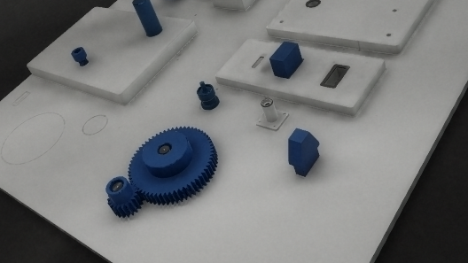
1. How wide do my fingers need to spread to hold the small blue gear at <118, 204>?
2.0 cm
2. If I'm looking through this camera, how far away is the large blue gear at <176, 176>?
34.2 cm
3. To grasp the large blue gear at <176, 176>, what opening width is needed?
6.0 cm
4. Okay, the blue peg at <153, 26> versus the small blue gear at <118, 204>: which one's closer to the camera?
the small blue gear
